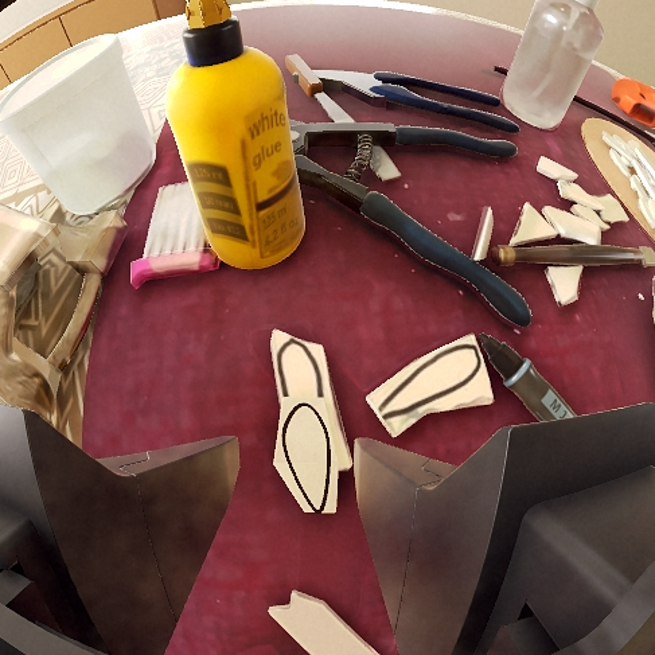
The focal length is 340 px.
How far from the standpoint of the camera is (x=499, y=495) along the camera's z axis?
26 mm

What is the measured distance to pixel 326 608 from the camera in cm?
9.7

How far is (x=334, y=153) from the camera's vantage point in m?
0.19

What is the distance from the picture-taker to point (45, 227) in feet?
0.32

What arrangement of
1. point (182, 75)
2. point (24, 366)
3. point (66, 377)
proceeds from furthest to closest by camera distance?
point (66, 377) → point (24, 366) → point (182, 75)

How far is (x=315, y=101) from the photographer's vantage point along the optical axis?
0.21 m

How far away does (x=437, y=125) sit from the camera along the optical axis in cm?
20.6

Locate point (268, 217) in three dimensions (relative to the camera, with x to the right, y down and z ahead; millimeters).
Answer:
(-23, -43, 125)

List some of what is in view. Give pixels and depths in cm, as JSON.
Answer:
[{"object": "dark blue nippers", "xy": [308, 168], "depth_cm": 16.0}, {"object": "yellow glue bottle", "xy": [254, 202], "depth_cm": 11.5}, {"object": "white pot", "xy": [71, 136], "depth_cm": 11.6}, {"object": "clear bottle", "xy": [550, 86], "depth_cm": 17.4}, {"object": "blue handled pliers", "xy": [362, 86], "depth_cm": 20.6}, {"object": "cream shard", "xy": [612, 215], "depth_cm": 17.7}]

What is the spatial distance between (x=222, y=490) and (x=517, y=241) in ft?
0.59

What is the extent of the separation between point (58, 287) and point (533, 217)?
0.28 metres

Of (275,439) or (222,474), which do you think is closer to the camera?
(222,474)

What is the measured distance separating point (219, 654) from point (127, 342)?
150 millimetres

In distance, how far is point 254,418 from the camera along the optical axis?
131 mm

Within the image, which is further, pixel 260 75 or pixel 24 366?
pixel 24 366

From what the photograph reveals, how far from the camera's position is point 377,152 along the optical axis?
0.18 metres

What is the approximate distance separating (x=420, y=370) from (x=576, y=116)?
0.35m

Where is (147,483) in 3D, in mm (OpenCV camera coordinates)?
(-31, 27, 47)
